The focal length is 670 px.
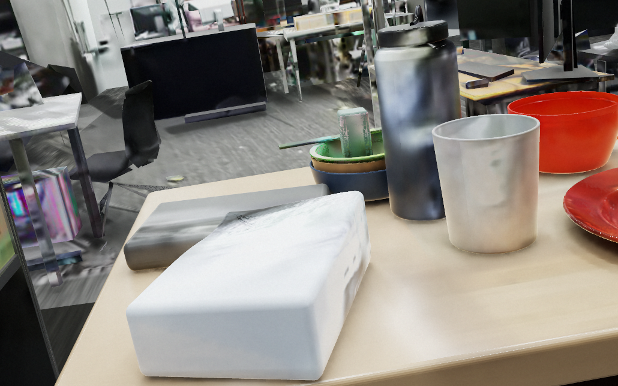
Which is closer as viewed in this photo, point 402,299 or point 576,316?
point 576,316

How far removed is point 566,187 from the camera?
79.1 centimetres

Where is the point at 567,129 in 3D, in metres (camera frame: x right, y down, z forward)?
(0.308, -0.076, 0.797)

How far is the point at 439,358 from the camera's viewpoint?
48.9cm

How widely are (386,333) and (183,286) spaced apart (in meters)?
0.163

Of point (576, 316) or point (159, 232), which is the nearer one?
point (576, 316)

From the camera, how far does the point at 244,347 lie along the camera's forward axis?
0.484 m

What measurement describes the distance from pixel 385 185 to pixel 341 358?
0.342 meters

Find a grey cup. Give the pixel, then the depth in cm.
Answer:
(484,182), 61.7 cm

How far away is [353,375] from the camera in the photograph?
19.07 inches

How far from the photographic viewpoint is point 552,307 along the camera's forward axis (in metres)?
0.533

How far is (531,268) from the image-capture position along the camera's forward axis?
0.604 m

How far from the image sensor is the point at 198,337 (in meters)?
0.492

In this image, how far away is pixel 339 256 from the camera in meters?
0.541

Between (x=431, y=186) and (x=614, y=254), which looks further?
(x=431, y=186)

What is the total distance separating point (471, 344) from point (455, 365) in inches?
0.98

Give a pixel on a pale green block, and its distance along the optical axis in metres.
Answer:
(355, 129), 0.829 metres

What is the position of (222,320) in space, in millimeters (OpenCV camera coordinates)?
(-62, 91, 481)
